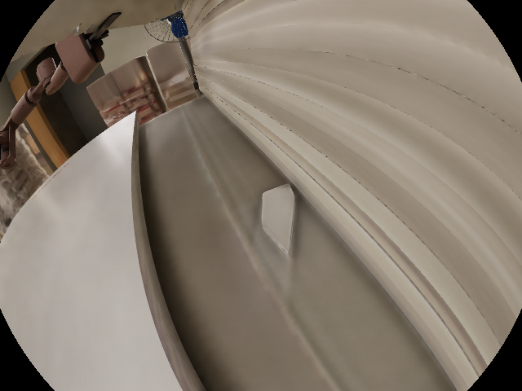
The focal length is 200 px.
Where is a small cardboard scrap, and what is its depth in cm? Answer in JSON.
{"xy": [281, 229], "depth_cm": 7.4}
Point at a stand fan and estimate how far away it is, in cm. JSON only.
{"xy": [174, 19], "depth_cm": 87.6}
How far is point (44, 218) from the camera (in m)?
0.108
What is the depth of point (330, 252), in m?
0.068
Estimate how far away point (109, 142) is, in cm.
17.9
